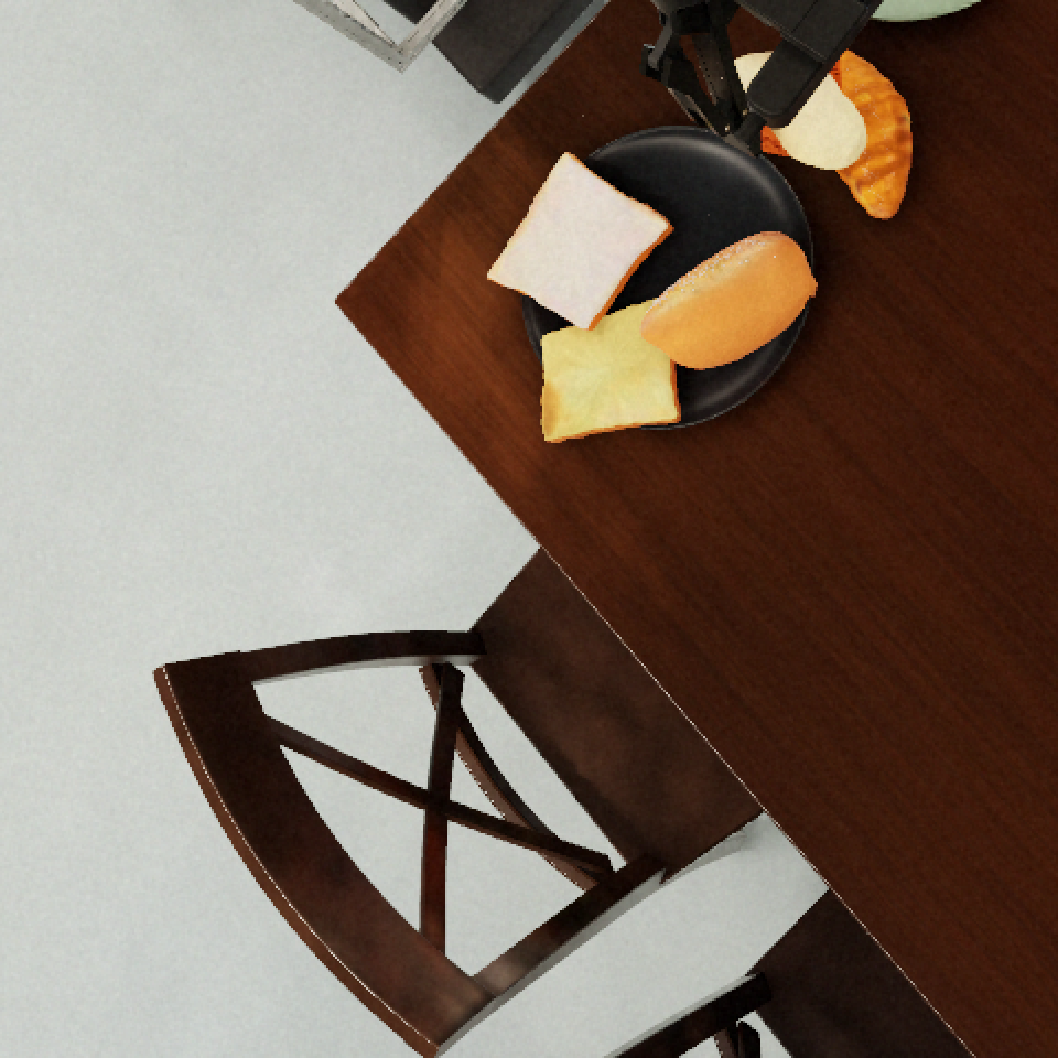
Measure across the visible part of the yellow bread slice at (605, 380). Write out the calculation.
True size: about 9.1 cm
Edges: (596, 326), (614, 429)
Apparent size = sqrt((614 - 596)^2 + (429 - 326)^2) = 105 px
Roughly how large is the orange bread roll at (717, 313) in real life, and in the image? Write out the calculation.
True size: about 13.6 cm
Edges: (659, 350), (806, 258)
Apparent size = sqrt((806 - 659)^2 + (350 - 258)^2) = 173 px
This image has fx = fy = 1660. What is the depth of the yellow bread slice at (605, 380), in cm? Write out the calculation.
Distance from the camera = focal length * true size / apparent size = 1660 * 9.1 / 105 = 143.9 cm
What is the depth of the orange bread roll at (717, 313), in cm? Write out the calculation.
Distance from the camera = focal length * true size / apparent size = 1660 * 13.6 / 173 = 130.5 cm
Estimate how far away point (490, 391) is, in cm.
145.8
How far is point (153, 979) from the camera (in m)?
2.46
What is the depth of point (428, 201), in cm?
149.0
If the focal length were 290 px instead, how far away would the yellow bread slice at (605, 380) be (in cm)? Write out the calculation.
Distance from the camera = focal length * true size / apparent size = 290 * 9.1 / 105 = 25.1 cm
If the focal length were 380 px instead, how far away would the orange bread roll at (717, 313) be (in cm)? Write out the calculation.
Distance from the camera = focal length * true size / apparent size = 380 * 13.6 / 173 = 29.9 cm
